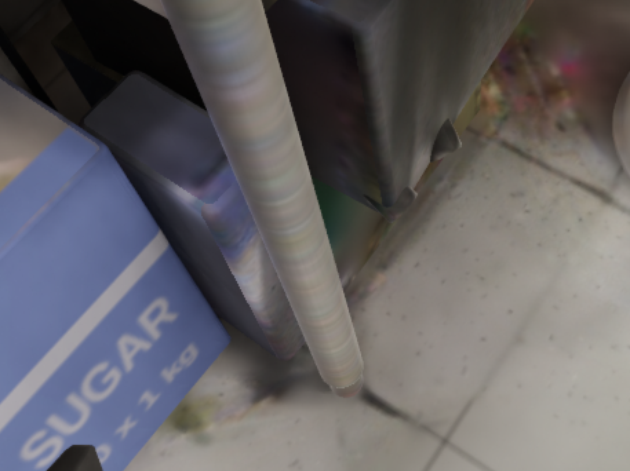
quick check: the surface at [188, 14] left or right of the tool tip
=> Left.
How should I move, left or right, to get my gripper in line with the surface at [211, 19]?
=> Left.
How much farther forward along the gripper's pointing direction is the surface at [188, 14] than the fingertips?
=> About 250mm.
